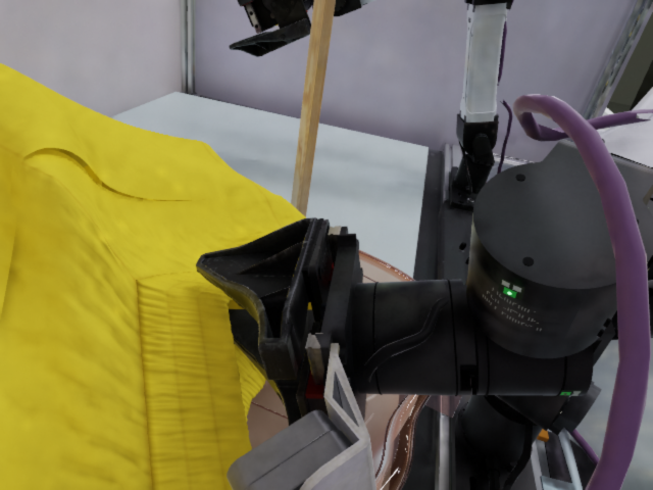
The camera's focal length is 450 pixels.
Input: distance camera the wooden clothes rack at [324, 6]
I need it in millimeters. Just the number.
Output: 450
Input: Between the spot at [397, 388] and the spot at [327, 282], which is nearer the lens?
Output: spot at [397, 388]
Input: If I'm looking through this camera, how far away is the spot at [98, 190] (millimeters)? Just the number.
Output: 300
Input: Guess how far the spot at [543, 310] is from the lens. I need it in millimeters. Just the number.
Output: 151
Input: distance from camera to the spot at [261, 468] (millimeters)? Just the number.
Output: 152
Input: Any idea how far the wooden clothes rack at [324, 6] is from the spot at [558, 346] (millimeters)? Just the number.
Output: 402
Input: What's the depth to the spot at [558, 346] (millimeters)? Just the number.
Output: 170
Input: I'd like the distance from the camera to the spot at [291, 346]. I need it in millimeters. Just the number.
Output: 187
